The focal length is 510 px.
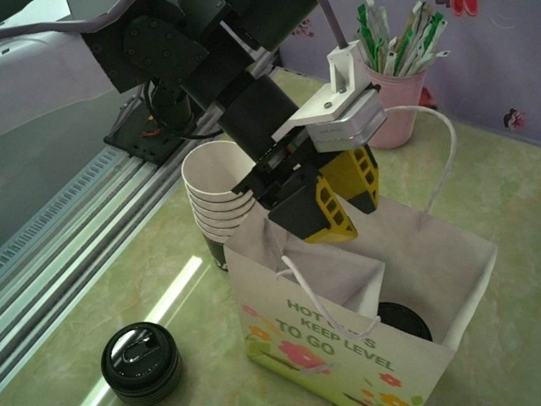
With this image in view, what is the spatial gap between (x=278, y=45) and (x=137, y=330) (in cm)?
39.8

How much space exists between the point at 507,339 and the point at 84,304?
0.574 m

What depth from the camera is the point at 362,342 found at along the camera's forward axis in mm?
445

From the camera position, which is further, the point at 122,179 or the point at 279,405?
the point at 122,179

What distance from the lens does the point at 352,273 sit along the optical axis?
0.554 metres

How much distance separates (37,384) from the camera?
25.12 inches

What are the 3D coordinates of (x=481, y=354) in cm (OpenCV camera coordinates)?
(27.1, 19.5, 64.6)

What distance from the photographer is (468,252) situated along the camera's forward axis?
46.2 centimetres

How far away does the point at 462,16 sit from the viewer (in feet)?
2.828

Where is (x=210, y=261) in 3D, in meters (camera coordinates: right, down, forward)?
(-0.089, 0.086, 0.748)

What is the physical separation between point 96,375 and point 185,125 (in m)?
0.443

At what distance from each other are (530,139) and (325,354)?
679mm

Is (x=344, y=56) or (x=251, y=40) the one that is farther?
(x=251, y=40)

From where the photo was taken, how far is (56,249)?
0.771m

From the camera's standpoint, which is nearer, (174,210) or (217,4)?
(217,4)

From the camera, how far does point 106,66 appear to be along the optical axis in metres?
0.334

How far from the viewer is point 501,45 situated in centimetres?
86.2
